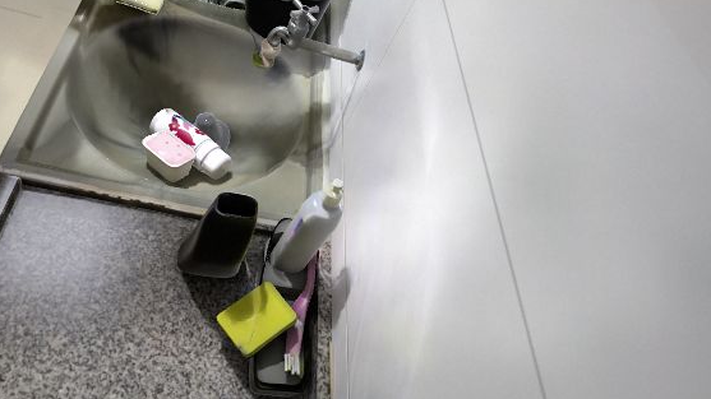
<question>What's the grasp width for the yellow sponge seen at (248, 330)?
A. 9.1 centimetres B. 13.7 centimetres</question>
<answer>A. 9.1 centimetres</answer>
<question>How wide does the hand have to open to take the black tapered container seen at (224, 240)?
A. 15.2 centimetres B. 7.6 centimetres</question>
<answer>B. 7.6 centimetres</answer>
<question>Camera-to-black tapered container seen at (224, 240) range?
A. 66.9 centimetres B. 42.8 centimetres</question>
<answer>A. 66.9 centimetres</answer>
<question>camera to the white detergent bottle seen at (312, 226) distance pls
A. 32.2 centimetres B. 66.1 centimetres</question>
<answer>B. 66.1 centimetres</answer>
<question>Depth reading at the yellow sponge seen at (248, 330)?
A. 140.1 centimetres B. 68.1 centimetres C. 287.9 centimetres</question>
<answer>B. 68.1 centimetres</answer>
